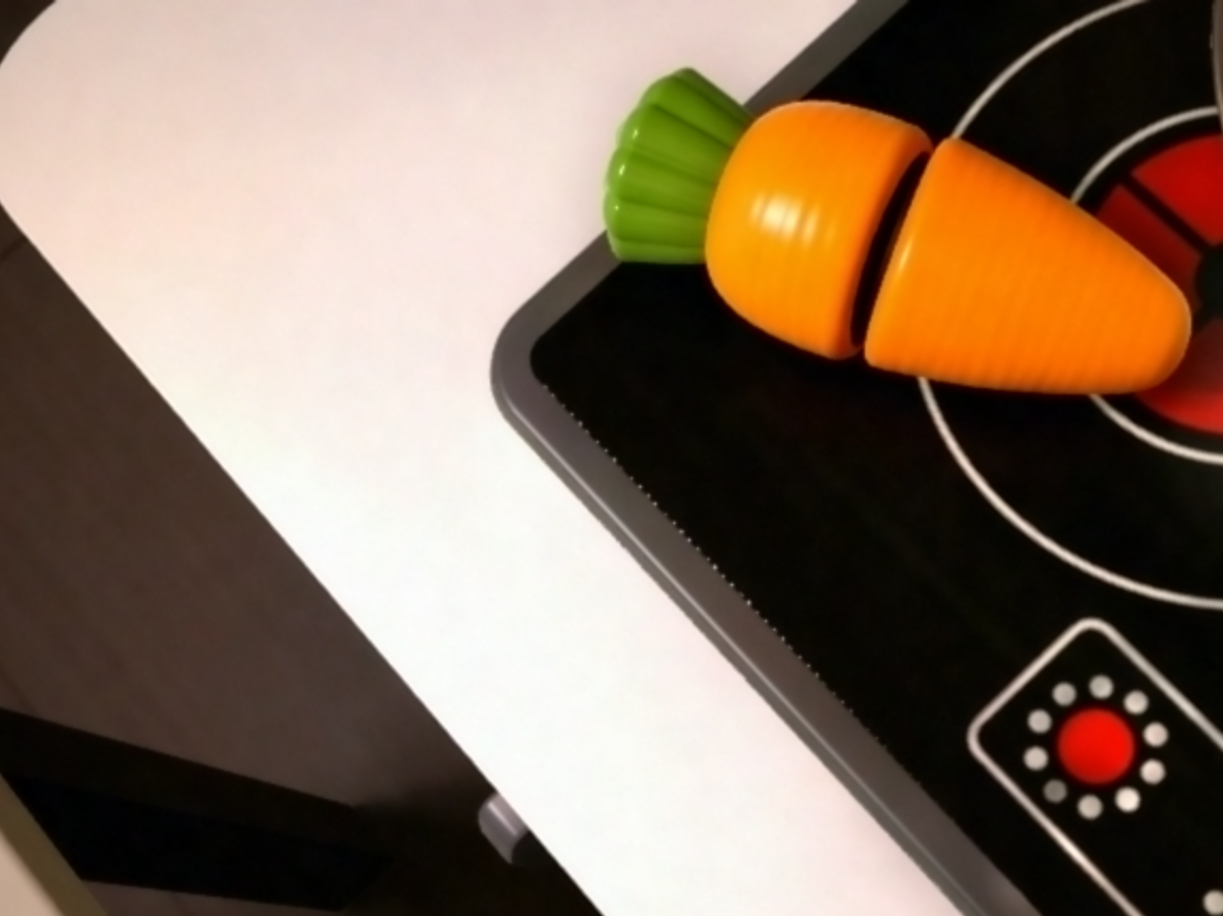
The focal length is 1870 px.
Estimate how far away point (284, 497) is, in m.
0.319
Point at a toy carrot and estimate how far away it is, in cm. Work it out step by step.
Location: (991, 263)
Endpoints: (981, 387), (1073, 203)
Apparent size = sqrt((1073 - 981)^2 + (387 - 203)^2) = 206 px
True size ≈ 3.0 cm
Distance from the camera = focal length * true size / apparent size = 1870 * 3.0 / 206 = 27.2 cm
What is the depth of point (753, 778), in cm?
29.4
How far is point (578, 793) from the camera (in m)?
0.298
